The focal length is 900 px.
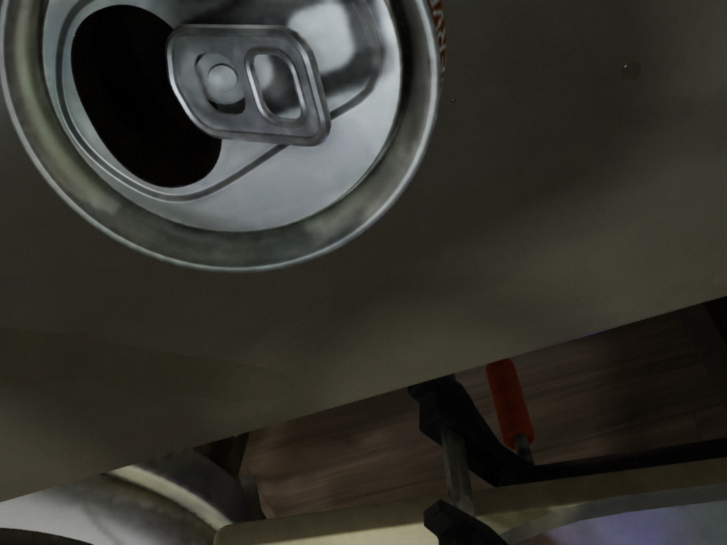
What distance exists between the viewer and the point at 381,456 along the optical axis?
5.256 feet

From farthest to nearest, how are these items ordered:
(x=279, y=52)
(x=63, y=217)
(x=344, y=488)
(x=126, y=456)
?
(x=344, y=488)
(x=126, y=456)
(x=63, y=217)
(x=279, y=52)

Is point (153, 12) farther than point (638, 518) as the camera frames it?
No

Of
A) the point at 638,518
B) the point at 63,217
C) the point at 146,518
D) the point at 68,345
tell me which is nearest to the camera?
the point at 63,217

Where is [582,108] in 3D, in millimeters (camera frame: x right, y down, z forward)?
(62, -46, 255)

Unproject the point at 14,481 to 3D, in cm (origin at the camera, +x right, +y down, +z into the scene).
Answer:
(-13.0, 7.8, 33.2)

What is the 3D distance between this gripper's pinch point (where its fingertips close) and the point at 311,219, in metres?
0.042

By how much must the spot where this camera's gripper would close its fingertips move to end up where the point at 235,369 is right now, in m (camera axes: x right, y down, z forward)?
(-0.035, 0.030, 0.219)

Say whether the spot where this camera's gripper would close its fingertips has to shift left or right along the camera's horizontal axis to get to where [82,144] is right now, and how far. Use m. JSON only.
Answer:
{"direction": "left", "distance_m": 0.028}

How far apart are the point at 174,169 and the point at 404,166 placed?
0.107 ft

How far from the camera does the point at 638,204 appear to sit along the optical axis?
0.891 ft

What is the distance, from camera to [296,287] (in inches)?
11.29

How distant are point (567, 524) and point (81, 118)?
43.8 centimetres

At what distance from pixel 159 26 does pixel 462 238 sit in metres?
0.170

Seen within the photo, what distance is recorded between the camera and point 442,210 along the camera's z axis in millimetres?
272

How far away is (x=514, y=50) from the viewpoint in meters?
0.246

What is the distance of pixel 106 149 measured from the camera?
118 millimetres

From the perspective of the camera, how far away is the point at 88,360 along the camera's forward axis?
0.302 meters

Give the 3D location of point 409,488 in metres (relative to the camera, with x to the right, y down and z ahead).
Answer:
(0.083, 0.394, 1.646)

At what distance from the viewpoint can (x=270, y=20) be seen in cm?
10.9

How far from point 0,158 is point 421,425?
0.345 meters

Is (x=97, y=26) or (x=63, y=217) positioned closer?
(x=97, y=26)

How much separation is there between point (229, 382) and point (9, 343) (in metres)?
0.074

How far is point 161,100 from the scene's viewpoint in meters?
0.124

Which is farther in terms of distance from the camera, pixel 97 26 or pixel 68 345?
pixel 68 345

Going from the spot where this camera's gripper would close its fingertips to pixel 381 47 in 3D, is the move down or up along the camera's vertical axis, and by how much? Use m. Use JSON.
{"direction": "up", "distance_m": 0.031}

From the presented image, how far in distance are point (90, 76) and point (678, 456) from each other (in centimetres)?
49.4
